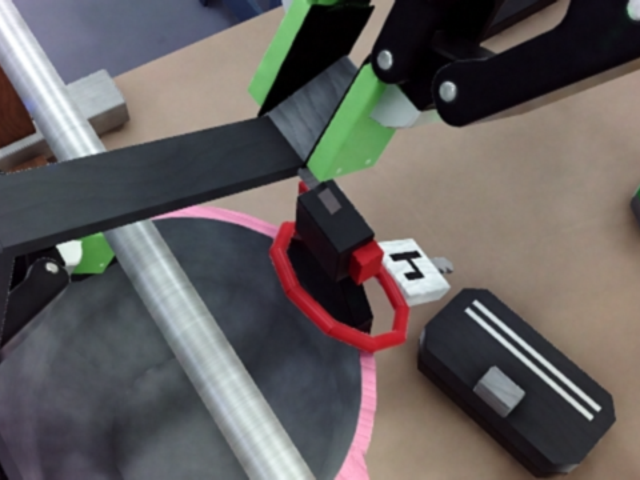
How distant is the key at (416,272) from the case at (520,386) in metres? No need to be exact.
0.12

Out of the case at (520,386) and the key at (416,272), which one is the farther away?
case

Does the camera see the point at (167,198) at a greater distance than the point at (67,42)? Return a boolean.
false

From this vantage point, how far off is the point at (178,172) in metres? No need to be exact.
0.22

